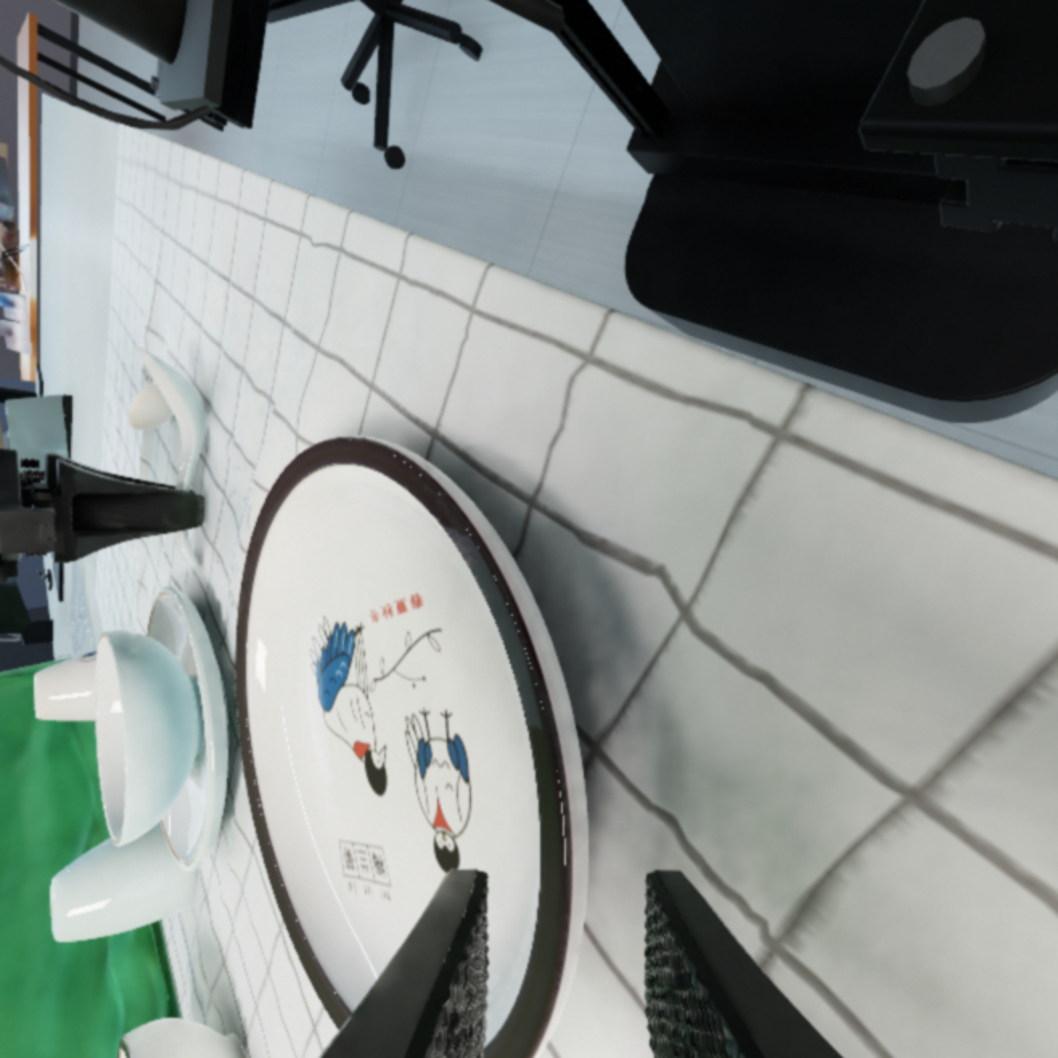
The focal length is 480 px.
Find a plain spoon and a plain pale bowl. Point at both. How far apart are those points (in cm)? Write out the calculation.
Plain spoon: pixel (176, 385), depth ≈ 29.0 cm
Plain pale bowl: pixel (158, 735), depth ≈ 26.6 cm
Gap across the image ≈ 20.1 cm
Depth gap = 29.0 - 26.6 = 2.4 cm
Straight-line distance = √(gap across the image² + depth gap²) = √(20.1² + 2.4²) = 20.2 cm
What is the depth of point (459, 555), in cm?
13.1
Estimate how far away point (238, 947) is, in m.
0.299
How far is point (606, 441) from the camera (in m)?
0.109
